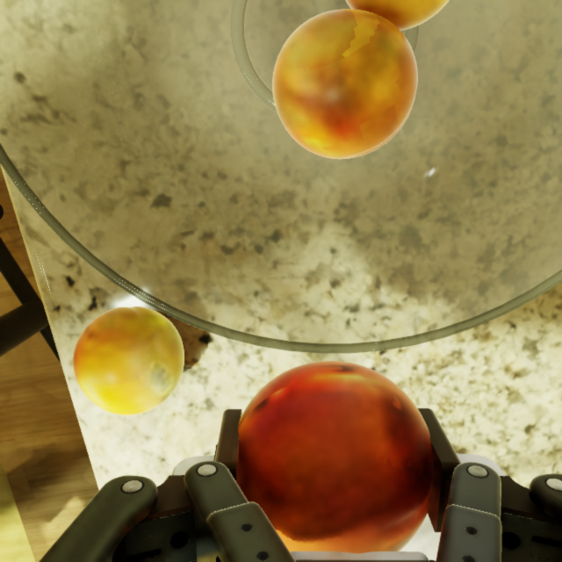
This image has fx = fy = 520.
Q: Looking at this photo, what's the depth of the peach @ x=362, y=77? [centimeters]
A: 21.2 centimeters
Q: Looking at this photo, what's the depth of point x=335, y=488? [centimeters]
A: 13.8 centimeters
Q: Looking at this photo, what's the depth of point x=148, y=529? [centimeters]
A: 12.7 centimeters
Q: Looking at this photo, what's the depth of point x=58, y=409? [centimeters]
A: 134.7 centimeters
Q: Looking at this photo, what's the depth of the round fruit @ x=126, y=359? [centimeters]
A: 27.1 centimeters
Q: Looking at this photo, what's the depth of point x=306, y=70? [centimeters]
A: 21.7 centimeters
